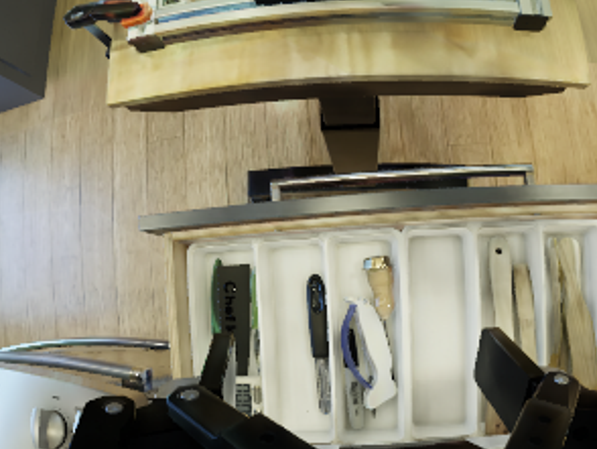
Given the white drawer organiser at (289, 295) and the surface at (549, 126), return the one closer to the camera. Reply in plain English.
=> In the comparison between the white drawer organiser at (289, 295) and the surface at (549, 126), the closer to the camera is the white drawer organiser at (289, 295).
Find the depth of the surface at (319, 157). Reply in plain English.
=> From the viewpoint of this photo, the surface at (319, 157) is 144.6 cm away.
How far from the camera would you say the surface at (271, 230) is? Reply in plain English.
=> The surface at (271, 230) has a depth from the camera of 58.2 cm.
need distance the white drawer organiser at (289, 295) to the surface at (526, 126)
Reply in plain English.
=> The real-world distance between the white drawer organiser at (289, 295) and the surface at (526, 126) is approximately 109.4 cm.
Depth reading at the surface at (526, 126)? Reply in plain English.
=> The camera is separated from the surface at (526, 126) by 135.8 cm.
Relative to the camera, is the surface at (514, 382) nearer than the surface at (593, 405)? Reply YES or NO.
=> NO
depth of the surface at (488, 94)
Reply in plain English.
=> The depth of the surface at (488, 94) is 58.7 cm.
